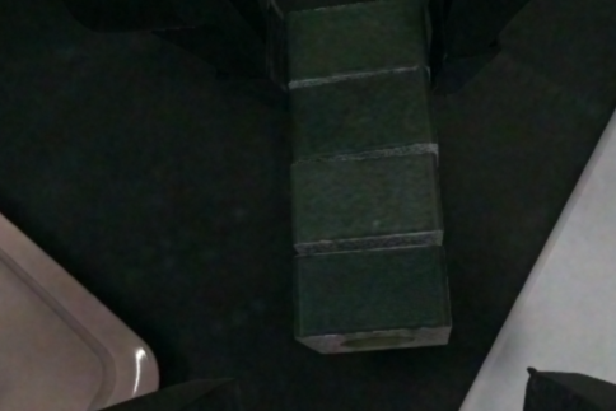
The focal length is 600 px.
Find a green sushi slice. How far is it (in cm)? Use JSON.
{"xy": [364, 42], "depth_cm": 15.4}
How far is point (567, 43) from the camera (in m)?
0.220
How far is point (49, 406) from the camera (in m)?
0.196
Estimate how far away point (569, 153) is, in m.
0.210
